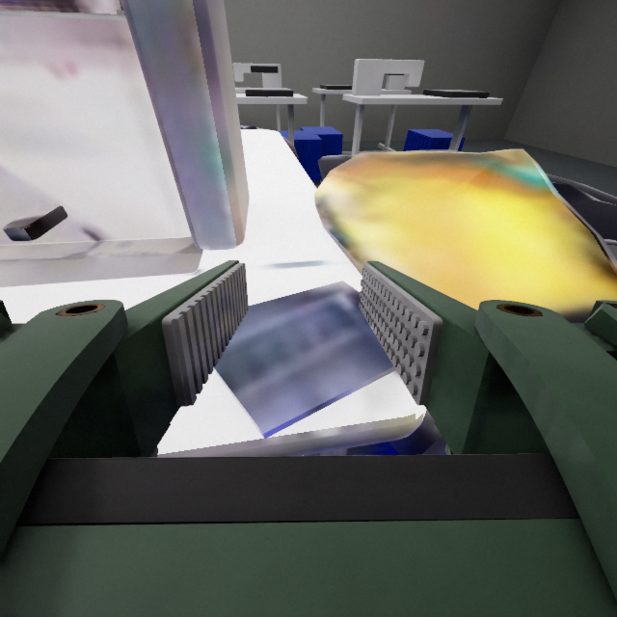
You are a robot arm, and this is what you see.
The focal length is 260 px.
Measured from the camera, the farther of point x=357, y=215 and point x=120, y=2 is point x=357, y=215.
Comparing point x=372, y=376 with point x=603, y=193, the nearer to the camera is point x=372, y=376.
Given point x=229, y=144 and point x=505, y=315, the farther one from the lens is point x=229, y=144.
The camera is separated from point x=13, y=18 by 14.6 centimetres.
